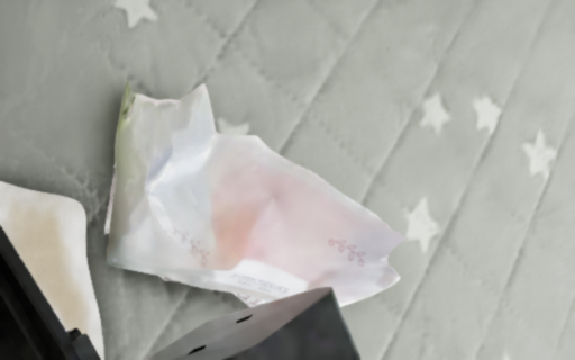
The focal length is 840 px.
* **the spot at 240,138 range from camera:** 315 millimetres
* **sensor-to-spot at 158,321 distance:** 346 millimetres
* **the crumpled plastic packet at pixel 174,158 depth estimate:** 311 millimetres
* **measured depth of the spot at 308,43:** 426 millimetres
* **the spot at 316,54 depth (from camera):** 428 millimetres
